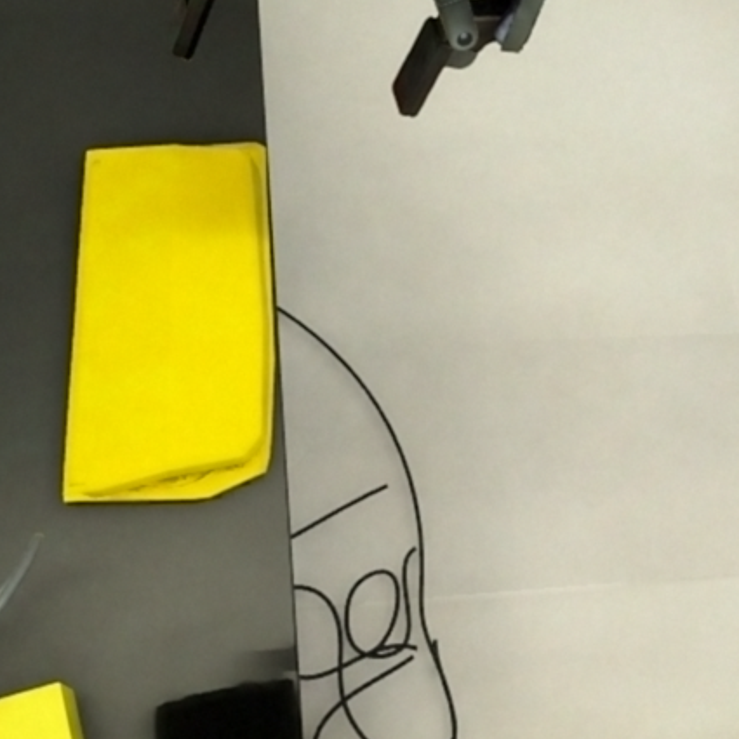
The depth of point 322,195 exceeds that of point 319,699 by 0.22 metres.
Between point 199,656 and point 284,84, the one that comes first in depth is point 199,656.
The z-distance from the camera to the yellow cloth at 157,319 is 0.51 metres.
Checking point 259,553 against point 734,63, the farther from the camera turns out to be point 734,63.
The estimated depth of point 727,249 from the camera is 1.39 metres.
